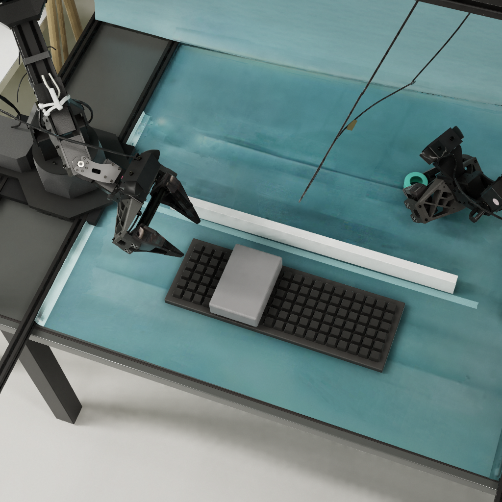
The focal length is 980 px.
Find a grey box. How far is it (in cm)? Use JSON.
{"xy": [247, 286], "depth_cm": 169.0}
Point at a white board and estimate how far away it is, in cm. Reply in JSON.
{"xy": [342, 251], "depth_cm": 173.6}
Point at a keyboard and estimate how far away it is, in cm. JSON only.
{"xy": [303, 308], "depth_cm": 170.6}
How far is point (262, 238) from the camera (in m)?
1.798
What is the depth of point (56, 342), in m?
1.716
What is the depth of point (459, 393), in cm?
163.0
